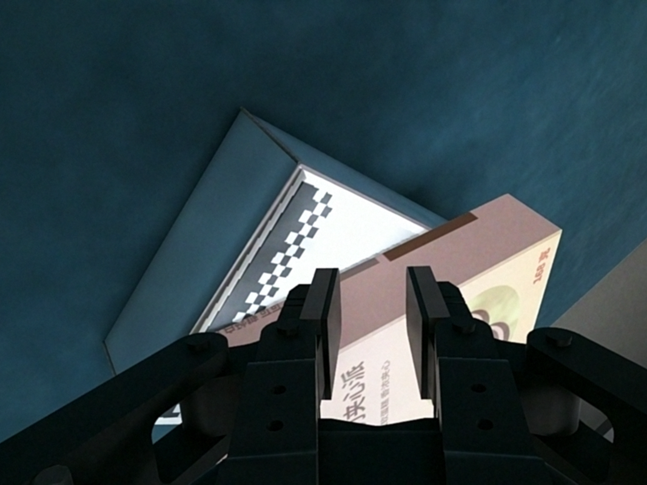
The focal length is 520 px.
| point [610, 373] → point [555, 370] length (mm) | 9 |
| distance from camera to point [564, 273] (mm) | 468 |
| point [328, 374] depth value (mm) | 126 |
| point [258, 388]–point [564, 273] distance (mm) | 447 |
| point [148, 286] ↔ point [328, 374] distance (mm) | 122 |
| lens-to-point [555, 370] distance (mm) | 98 |
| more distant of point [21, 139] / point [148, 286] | point [148, 286] |
